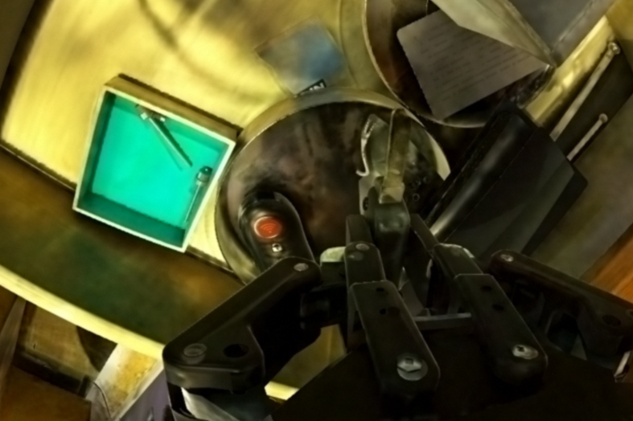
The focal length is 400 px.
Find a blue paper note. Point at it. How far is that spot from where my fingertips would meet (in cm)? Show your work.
Where the fingertips would meet: pixel (382, 233), depth ≈ 17.2 cm
Blue paper note: pixel (293, 58), depth ≈ 17.7 cm
Forward = object depth − fingertip depth = 17.7 − 17.2 = 0.5 cm
Right of the fingertips ≈ -4.0 cm
Down from the fingertips ≈ -8.1 cm
Straight-line distance = √(forward² + right² + down²) = √(0.5² + (-4.0)² + (-8.1)²) = 9.0 cm
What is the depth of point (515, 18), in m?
0.091
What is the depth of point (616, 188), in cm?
20.2
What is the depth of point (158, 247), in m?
0.212
